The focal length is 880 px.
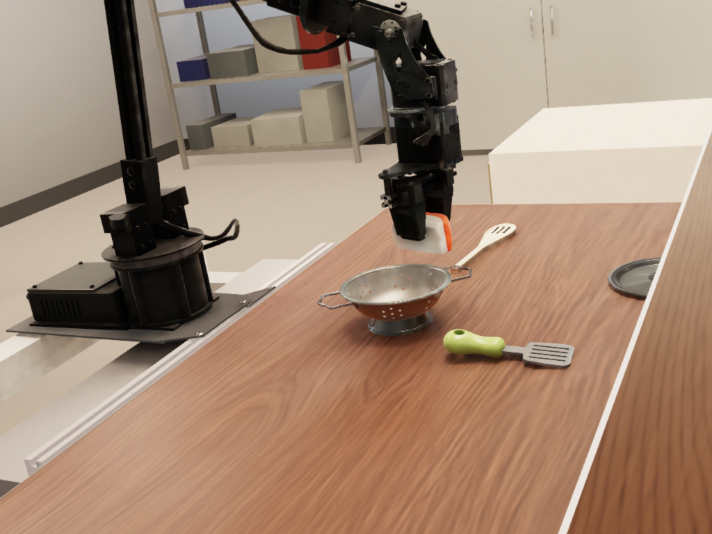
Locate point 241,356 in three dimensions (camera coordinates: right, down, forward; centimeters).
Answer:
(-9.8, 7.7, 75.7)

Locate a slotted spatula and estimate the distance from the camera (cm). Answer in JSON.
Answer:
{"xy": [496, 350], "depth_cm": 67.6}

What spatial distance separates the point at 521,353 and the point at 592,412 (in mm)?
96

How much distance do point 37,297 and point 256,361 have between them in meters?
0.324

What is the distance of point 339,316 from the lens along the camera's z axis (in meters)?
0.812

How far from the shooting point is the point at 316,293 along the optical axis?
880 mm

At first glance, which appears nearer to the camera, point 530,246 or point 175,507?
point 175,507

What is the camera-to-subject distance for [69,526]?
0.546 m

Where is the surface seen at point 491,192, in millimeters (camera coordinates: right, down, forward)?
(235, -130, 1533)

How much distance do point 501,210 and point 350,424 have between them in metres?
0.511

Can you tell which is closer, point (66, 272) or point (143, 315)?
point (143, 315)

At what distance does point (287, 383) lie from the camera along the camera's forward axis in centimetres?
69.4

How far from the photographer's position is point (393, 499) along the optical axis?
52.5 cm

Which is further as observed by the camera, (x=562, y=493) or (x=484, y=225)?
(x=484, y=225)

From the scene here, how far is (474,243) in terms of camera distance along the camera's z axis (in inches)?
37.68

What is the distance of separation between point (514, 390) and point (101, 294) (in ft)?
1.516

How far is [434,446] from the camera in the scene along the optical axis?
1.885 feet

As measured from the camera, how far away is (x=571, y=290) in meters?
0.792

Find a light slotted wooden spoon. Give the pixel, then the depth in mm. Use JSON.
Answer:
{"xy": [489, 239], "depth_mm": 945}

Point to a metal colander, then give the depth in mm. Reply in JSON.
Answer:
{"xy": [412, 309], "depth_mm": 734}
